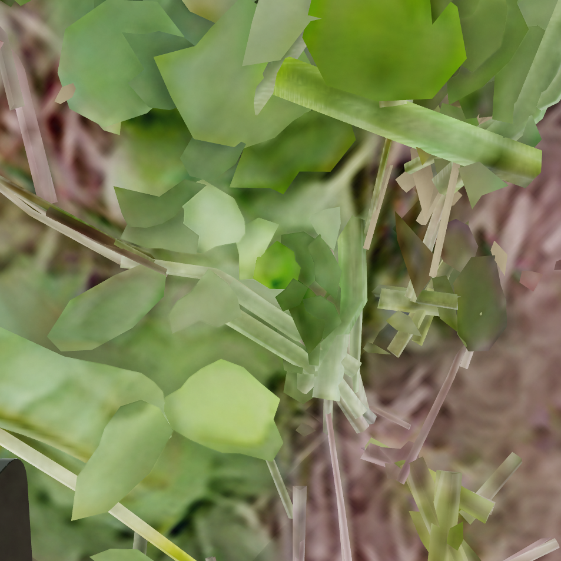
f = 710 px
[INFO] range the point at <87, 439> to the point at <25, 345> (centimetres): 4
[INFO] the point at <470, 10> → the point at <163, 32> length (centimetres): 7
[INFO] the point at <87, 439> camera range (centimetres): 22
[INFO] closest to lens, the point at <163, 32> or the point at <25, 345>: point at <163, 32>
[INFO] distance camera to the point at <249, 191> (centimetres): 21
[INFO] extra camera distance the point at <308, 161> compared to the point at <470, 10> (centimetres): 6
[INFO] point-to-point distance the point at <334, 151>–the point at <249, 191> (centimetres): 3
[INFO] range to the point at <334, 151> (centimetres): 19
